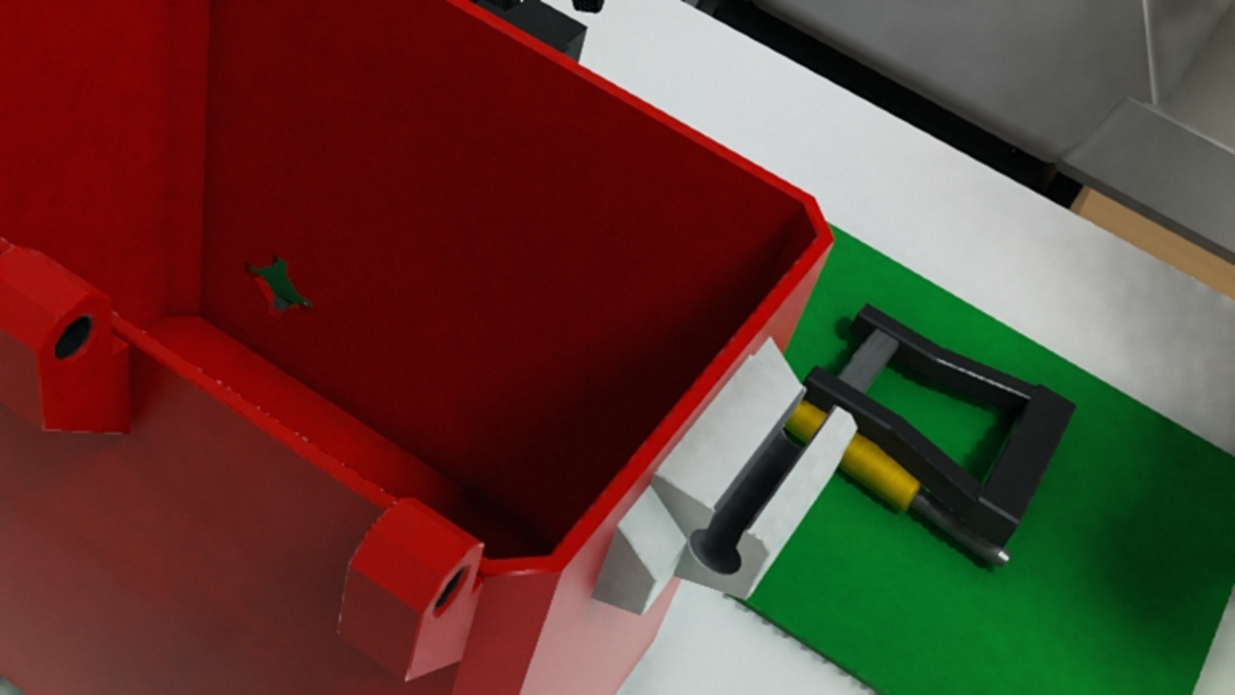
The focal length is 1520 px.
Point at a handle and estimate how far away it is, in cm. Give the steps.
Position in the image: (1036, 415)
Opposite edges: (847, 362), (1041, 478)
Size in pixels = sqrt((1041 - 847)^2 + (478 - 362)^2) = 226 px
True size ≈ 6.2 cm
Distance from the camera = focal length * true size / size in pixels = 1520 * 6.2 / 226 = 41.7 cm
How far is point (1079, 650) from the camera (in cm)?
40.3
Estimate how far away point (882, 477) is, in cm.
41.6
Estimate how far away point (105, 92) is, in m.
0.332
